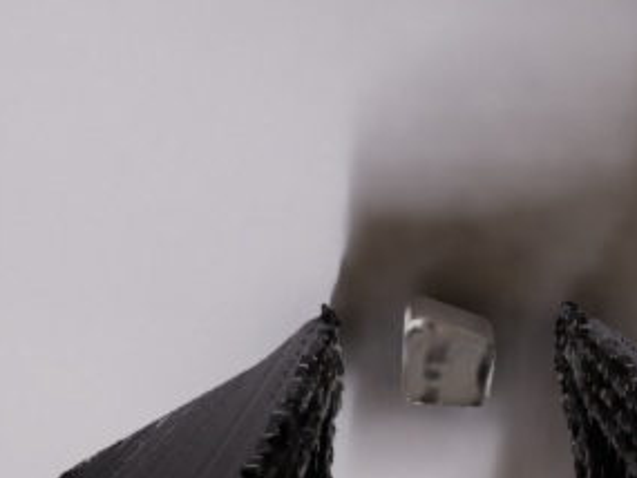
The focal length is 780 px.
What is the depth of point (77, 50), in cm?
13.6
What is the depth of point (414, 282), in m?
0.153
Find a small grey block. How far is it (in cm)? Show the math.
Pixel: (436, 331)
Endpoints: (444, 406), (452, 306)
Span in the image = √((452 - 444)² + (406 - 306)²) = 100 px
Physical span ≈ 1.9 cm
Depth = focal length × physical span / span in the image = 780 × 1.9 / 100 = 14.8 cm
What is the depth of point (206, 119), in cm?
14.1
